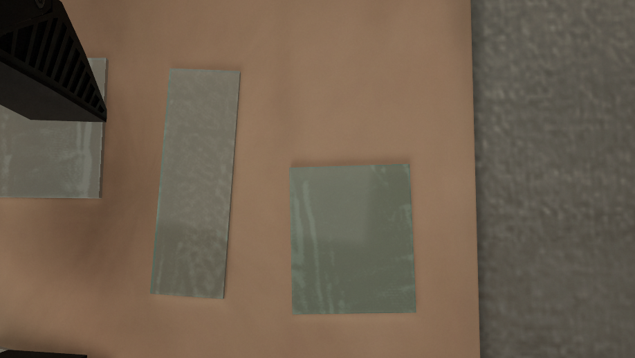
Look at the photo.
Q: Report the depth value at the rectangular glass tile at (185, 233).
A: approximately 0.208 m
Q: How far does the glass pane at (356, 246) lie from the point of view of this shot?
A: approximately 0.206 m
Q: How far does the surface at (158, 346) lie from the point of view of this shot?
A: approximately 0.205 m
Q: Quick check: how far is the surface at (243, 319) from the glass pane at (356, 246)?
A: approximately 0.049 m
